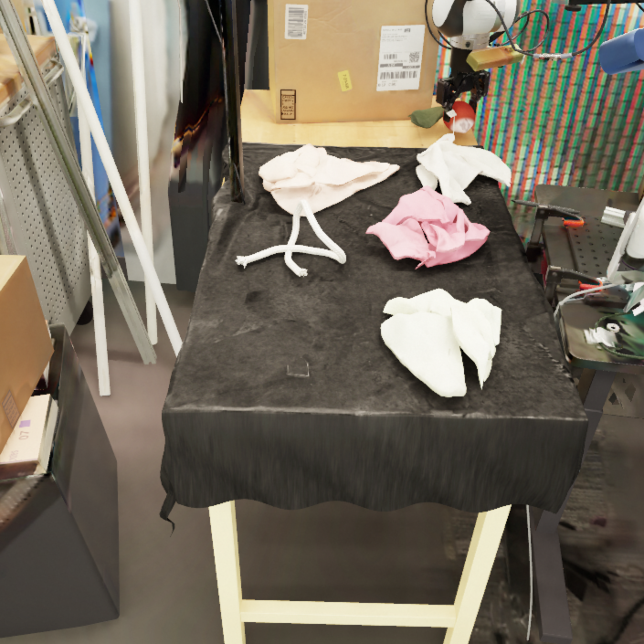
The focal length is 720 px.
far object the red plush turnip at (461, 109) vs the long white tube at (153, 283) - the long white tube
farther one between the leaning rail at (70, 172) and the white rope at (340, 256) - the leaning rail
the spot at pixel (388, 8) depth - 1.66 metres
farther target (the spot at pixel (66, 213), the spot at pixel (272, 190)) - the spot at pixel (66, 213)
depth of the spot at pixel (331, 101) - 1.78 metres
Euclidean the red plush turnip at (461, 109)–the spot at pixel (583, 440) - 0.95 metres
